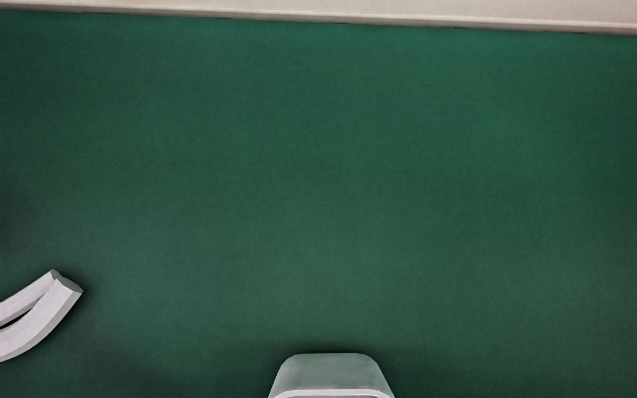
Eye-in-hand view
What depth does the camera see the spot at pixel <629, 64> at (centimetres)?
Roughly 15.9 centimetres.
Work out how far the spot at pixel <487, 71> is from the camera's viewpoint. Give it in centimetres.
Its depth is about 15.9 centimetres.
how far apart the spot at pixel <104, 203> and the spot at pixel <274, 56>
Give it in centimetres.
Approximately 6.6 centimetres.
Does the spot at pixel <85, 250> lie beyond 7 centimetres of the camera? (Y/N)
Y.
